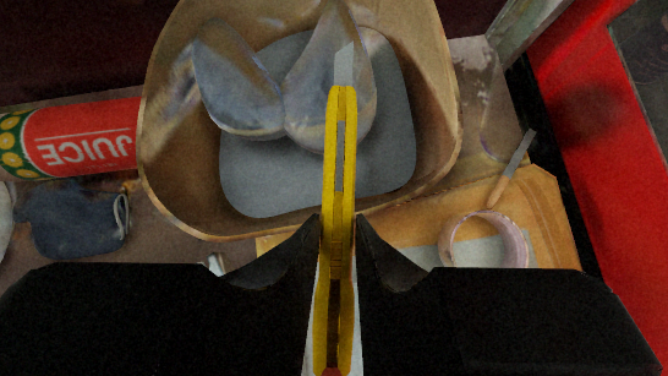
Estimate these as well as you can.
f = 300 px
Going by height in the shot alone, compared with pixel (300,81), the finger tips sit lower.
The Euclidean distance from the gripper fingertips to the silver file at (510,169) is 333 mm.
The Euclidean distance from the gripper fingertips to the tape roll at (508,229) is 291 mm.
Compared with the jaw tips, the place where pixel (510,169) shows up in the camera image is higher.
